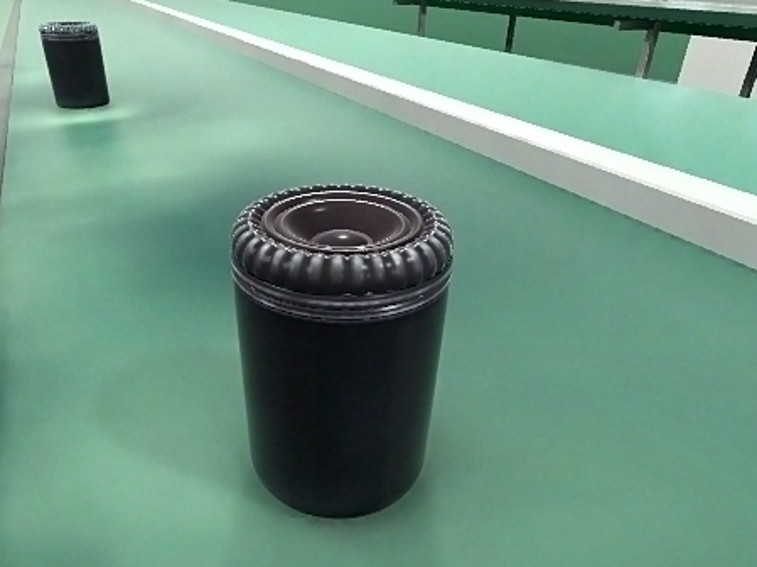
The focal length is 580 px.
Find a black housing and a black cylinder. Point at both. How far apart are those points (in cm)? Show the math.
Black housing: pixel (304, 307), depth: about 13.7 cm
Black cylinder: pixel (63, 44), depth: about 62.8 cm
Offset across the image: about 40.4 cm
Depth offset = 62.8 - 13.7 = 49.1 cm
Distance = sqrt(offset across the image^2 + depth offset^2) = sqrt(40.4^2 + 49.1^2) = 63.6 cm
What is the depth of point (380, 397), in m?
0.151
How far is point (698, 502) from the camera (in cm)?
18.5
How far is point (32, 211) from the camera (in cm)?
39.3
